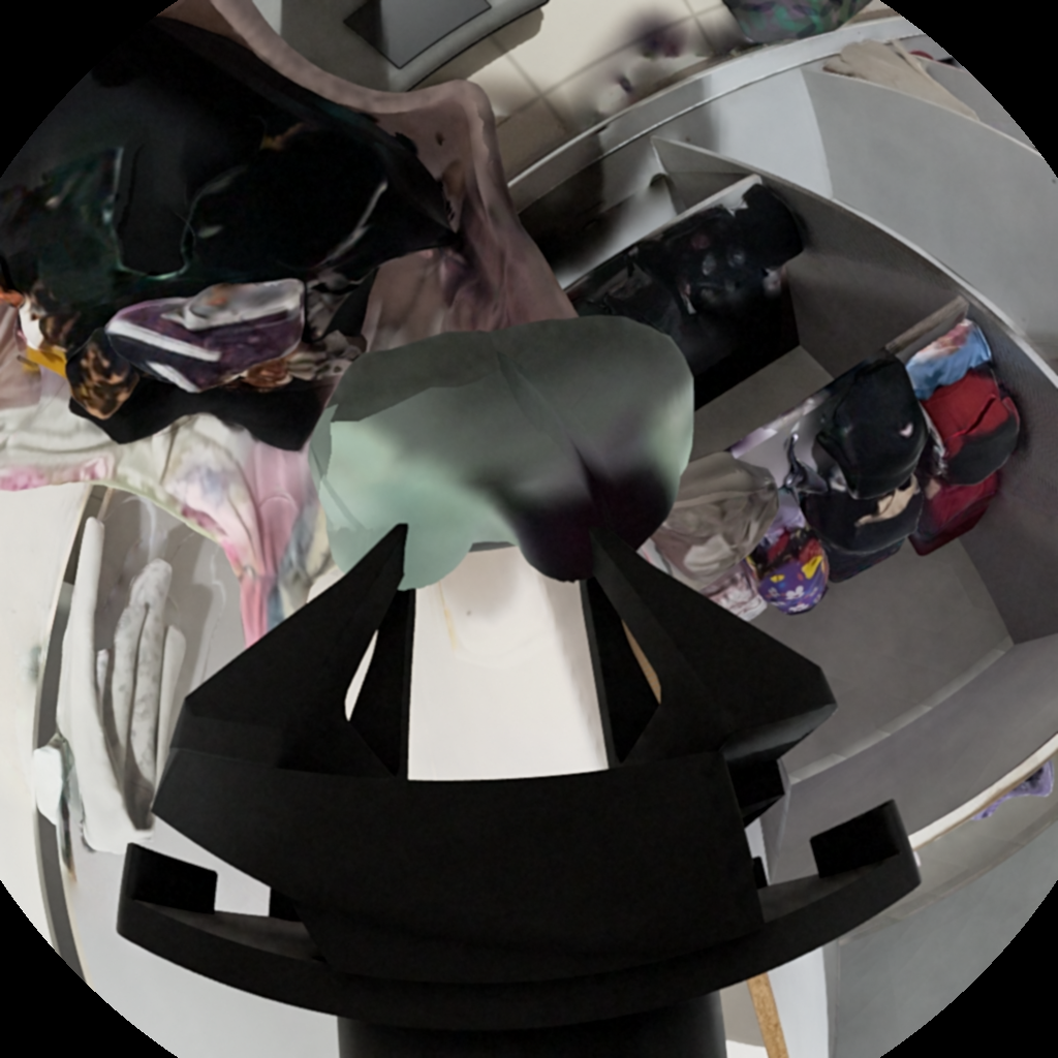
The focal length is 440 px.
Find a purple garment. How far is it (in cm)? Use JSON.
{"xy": [226, 317], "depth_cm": 29.0}
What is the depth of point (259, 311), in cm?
30.8
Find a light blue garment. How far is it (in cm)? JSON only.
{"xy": [936, 370], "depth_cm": 29.4}
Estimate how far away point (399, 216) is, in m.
0.310
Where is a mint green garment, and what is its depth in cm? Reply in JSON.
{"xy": [502, 475], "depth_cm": 10.2}
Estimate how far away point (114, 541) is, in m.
0.641
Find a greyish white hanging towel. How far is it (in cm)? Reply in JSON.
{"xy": [139, 690], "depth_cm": 50.9}
